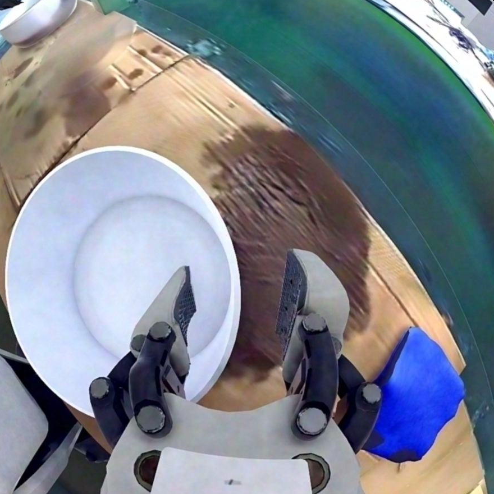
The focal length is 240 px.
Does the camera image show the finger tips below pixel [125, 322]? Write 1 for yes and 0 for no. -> 0
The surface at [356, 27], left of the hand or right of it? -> Right
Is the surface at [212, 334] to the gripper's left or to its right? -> Left
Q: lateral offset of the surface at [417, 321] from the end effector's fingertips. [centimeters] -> Right by 17.6 centimeters
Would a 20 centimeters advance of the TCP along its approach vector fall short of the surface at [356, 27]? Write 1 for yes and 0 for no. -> 1
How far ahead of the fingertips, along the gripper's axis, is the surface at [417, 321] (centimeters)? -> 0.8 centimeters
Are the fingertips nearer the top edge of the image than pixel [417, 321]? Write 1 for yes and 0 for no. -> 1
